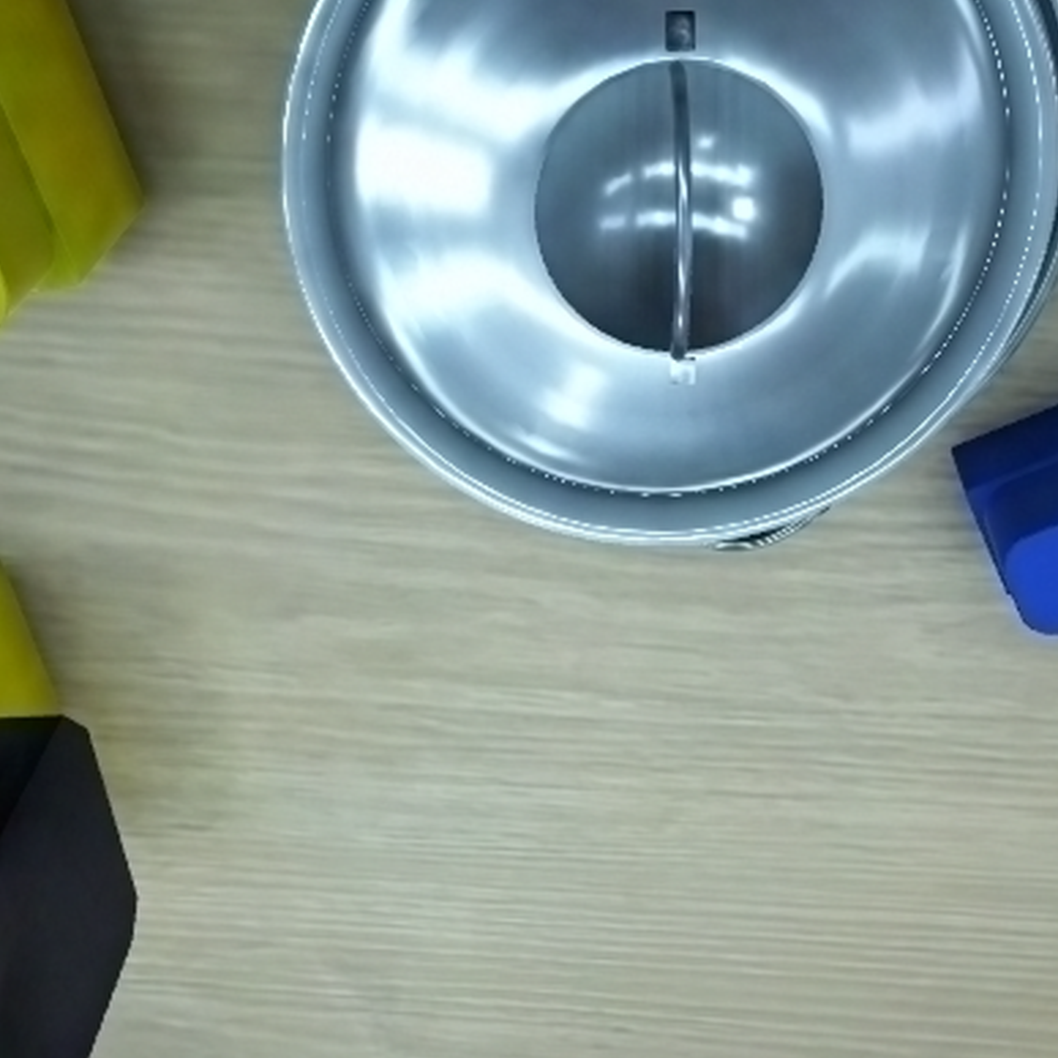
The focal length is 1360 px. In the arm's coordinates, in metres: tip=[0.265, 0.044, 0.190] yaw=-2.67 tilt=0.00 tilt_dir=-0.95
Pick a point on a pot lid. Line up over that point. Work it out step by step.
Pot lid: at (764, 252)
Spot straight below the gripper: (678, 202)
Error right in the image ≈ 0.015 m
Error up in the image ≈ -0.014 m
Image right, in the arm's axes = (cos(yaw), sin(yaw)) = (cos(-2.67), sin(-2.67)) = (-0.891, -0.454)
Image up, in the arm's axes = (-sin(yaw), cos(yaw)) = (0.454, -0.891)
Move = error right × image right + error up × image up = 0.015 × (-0.891, -0.454) + (-0.014) × (0.454, -0.891) = (-0.020, 0.006) m
Goal = tip + move = (0.265, 0.044) + (-0.020, 0.006) = (0.245, 0.050) m
Distance to move = √((-0.020)² + 0.006²) = 0.021 m
Lined up before moving (within 0.02 m)? 0.021 ≥ 0.02, so no
